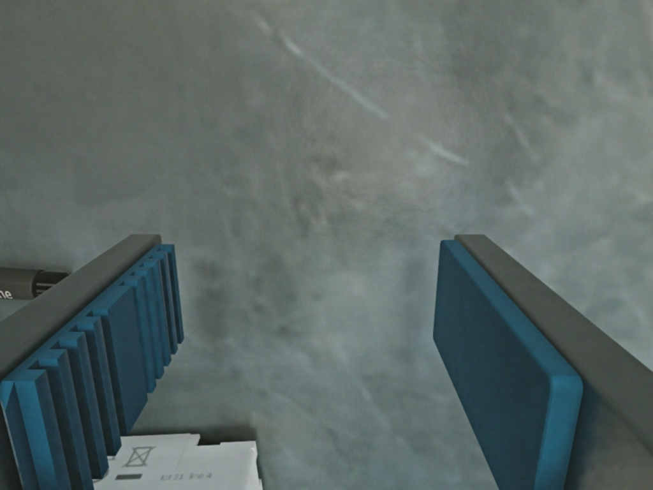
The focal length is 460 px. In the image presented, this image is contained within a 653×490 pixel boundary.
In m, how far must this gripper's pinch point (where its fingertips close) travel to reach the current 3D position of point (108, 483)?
0.10

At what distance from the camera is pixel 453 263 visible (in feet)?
0.26

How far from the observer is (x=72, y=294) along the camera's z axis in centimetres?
6.2

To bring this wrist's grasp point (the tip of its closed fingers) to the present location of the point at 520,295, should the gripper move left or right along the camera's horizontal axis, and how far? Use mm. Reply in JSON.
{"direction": "right", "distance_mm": 29}

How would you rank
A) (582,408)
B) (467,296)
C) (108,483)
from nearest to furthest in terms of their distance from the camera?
1. (582,408)
2. (467,296)
3. (108,483)

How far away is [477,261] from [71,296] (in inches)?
2.37

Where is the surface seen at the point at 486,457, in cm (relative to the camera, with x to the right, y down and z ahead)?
(2.2, 2.9, 6.3)

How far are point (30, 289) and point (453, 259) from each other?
11.5 cm

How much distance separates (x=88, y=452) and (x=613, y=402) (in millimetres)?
59

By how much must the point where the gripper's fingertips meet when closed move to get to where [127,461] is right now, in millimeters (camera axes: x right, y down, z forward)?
(-58, 58, 52)

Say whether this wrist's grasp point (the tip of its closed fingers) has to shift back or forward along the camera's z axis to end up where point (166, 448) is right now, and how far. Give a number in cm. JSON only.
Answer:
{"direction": "forward", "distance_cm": 5.6}

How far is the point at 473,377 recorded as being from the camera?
6.8cm

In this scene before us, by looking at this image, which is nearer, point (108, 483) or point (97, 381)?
point (97, 381)

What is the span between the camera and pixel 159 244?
0.292 ft

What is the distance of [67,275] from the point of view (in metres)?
0.13

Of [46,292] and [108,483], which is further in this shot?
[108,483]

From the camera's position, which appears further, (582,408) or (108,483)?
(108,483)

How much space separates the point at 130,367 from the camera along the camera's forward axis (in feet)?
0.22

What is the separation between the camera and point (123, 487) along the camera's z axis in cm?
13.4

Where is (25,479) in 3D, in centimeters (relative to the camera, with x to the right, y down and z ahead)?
(-3.1, 2.4, 4.7)

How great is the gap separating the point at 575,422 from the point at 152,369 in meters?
0.06

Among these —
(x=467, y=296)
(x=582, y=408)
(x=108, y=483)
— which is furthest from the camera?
(x=108, y=483)

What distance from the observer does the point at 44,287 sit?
0.13 m

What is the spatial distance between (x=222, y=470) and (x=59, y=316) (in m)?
0.10

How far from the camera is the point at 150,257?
0.08 meters

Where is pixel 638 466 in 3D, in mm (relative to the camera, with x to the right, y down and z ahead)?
(25, 18, 37)

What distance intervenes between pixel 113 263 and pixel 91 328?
19 millimetres
